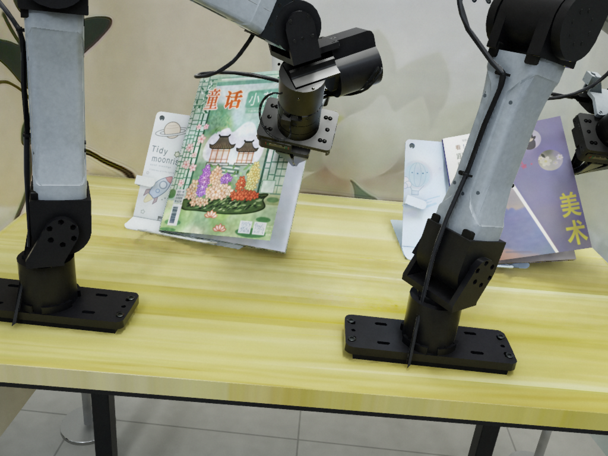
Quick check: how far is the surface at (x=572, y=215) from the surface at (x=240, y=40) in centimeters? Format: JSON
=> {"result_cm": 63.0}
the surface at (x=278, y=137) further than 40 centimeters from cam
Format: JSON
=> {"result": true}
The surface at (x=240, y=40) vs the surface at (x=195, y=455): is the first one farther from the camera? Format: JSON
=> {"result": false}
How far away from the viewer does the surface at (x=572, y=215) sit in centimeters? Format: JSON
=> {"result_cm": 88.1}
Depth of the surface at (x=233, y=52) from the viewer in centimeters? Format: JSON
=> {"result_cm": 103.2}
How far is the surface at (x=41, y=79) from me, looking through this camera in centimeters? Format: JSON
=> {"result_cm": 57.5}
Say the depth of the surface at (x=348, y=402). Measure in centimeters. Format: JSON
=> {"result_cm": 61.9}
